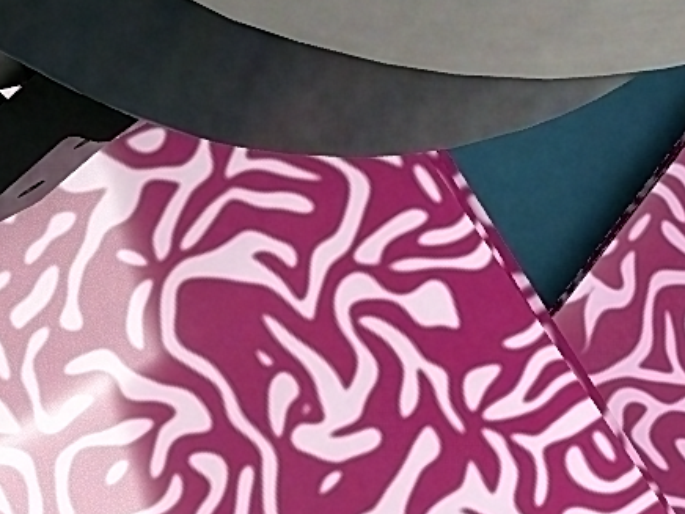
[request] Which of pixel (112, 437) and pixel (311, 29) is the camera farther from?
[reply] Pixel (112, 437).
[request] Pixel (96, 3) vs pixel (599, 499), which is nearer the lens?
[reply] Pixel (96, 3).
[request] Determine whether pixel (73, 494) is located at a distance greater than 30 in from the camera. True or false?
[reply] False.
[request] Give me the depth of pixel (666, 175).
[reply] 20.0 in.
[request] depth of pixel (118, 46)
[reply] 10.3 in.
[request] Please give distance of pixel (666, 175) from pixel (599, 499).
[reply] 4.3 in.
